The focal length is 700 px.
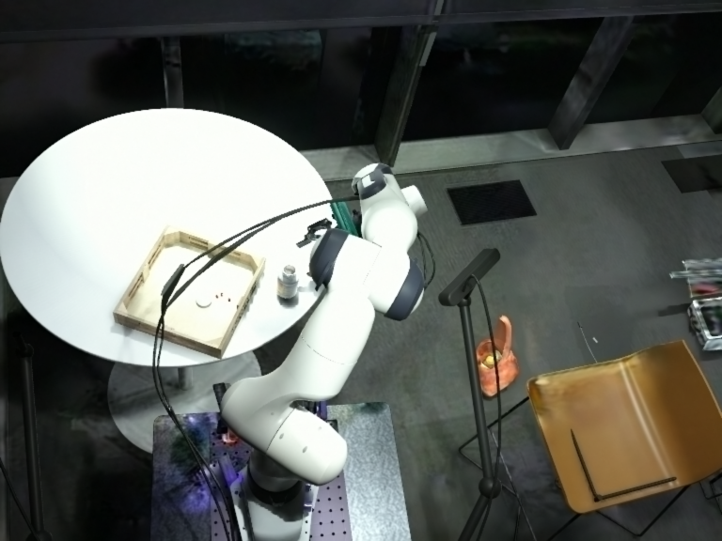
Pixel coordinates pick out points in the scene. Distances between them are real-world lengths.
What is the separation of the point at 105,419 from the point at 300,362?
5.735ft

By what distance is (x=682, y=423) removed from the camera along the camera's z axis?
213.3 centimetres

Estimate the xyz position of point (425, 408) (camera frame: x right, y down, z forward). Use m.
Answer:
(0.267, 0.571, 2.891)

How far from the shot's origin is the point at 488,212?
355.6 cm

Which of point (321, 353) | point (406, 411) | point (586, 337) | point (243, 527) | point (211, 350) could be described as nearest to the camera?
point (321, 353)

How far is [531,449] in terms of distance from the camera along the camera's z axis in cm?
286.4

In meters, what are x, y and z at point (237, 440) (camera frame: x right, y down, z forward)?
(-0.289, 0.397, 1.630)

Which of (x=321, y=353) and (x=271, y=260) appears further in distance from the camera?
(x=271, y=260)

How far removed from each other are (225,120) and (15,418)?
1.399 metres

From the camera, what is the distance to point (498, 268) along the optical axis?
336.7cm

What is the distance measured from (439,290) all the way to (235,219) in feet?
4.829

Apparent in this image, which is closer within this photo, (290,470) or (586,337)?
(290,470)

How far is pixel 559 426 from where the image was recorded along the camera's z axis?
2148 mm

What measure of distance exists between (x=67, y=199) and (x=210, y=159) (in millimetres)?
419

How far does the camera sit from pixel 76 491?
2491 mm

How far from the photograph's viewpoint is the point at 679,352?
2.117 m

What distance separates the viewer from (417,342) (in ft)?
10.048
